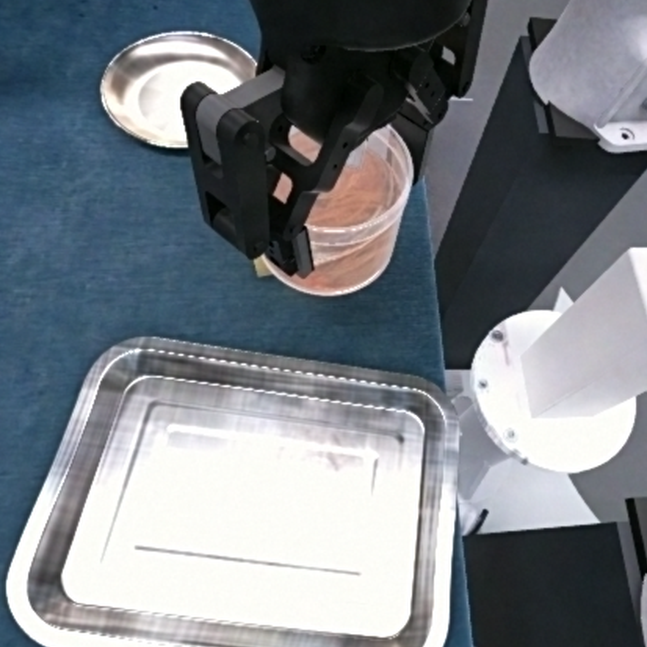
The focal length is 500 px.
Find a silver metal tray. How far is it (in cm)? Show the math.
Pixel: (138, 530)
Opposite edges: (44, 485), (452, 546)
Span in pixels = √((452 - 44)² + (546 - 485)²) = 413 px
True span ≈ 25.0 cm
Distance = focal length · true span / span in pixels = 500 · 25.0 / 413 = 30.3 cm
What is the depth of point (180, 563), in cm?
30.2
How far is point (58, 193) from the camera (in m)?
0.394
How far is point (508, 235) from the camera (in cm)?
65.2
